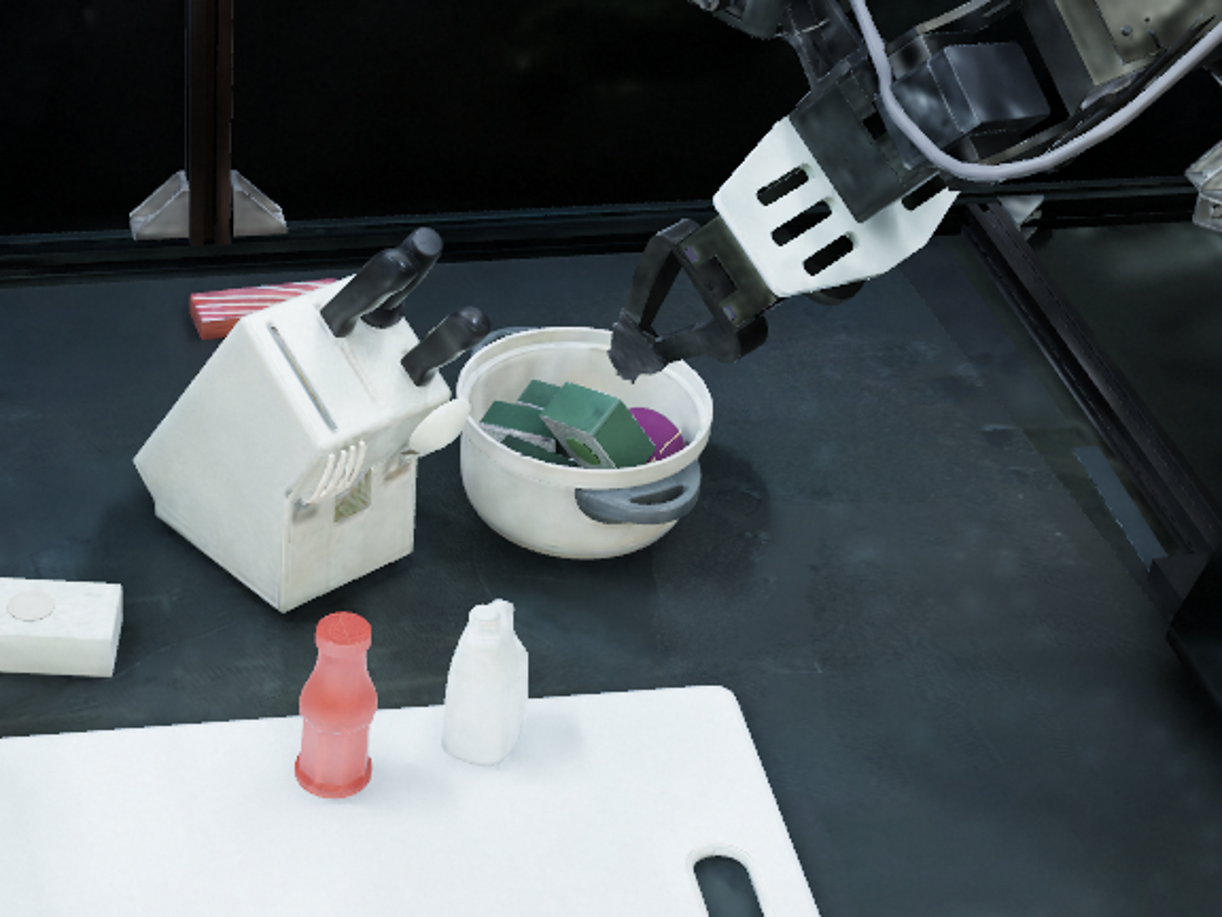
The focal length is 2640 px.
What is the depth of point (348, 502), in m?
1.142
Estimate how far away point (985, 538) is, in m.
1.240
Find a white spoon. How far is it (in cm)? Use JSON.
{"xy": [433, 440], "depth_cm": 109.4}
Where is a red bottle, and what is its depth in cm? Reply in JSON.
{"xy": [346, 710], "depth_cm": 101.0}
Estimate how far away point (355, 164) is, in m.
1.360
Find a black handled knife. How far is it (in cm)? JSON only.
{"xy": [467, 327], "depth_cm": 105.3}
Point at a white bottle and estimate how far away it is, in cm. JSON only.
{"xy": [482, 735], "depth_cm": 104.9}
